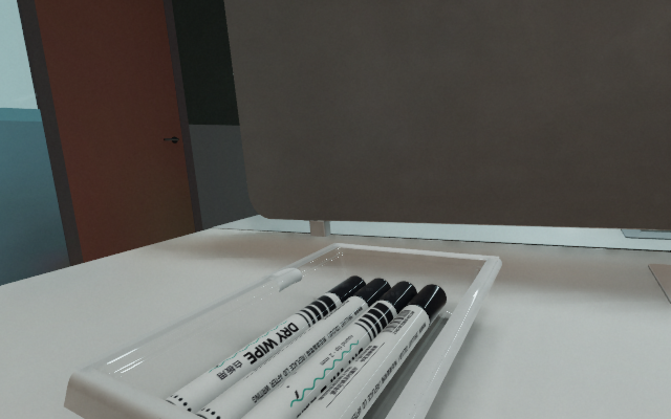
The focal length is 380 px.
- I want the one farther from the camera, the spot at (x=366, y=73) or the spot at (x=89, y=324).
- The spot at (x=366, y=73) is the more distant one.
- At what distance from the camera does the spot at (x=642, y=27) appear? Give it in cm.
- Around 26.4 cm.
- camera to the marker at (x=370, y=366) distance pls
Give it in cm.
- It's 13.9 cm away.
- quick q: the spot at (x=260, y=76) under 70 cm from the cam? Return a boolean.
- true
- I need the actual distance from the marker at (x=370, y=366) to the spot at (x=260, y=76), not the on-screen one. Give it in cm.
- roughly 38.1 cm
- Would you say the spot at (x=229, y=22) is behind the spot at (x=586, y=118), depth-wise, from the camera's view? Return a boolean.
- true
